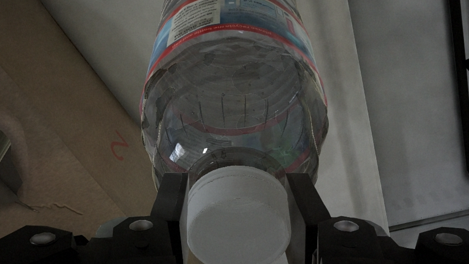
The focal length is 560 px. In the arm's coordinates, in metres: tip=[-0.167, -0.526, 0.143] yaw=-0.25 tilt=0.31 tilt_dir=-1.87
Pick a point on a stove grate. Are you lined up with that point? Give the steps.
Stove grate: at (458, 59)
Where the gripper would land: (234, 77)
Error right in the image ≈ 0.153 m
Error up in the image ≈ -0.055 m (as if seen from straight overhead; perspective puts the point's pixel above the landing spot)
Image right, in the arm's axes = (cos(yaw), sin(yaw)) = (cos(-0.25), sin(-0.25)) = (0.969, -0.247)
Image up, in the arm's axes = (-sin(yaw), cos(yaw)) = (0.247, 0.969)
Move = error right × image right + error up × image up = 0.153 × (0.969, -0.247) + (-0.055) × (0.247, 0.969) = (0.135, -0.091) m
Goal = tip + move = (-0.167, -0.526) + (0.135, -0.091) = (-0.032, -0.617) m
Length of the move = √(0.135² + (-0.091)²) = 0.163 m
Lined up (within 0.02 m)? 0.163 ≥ 0.02, so no
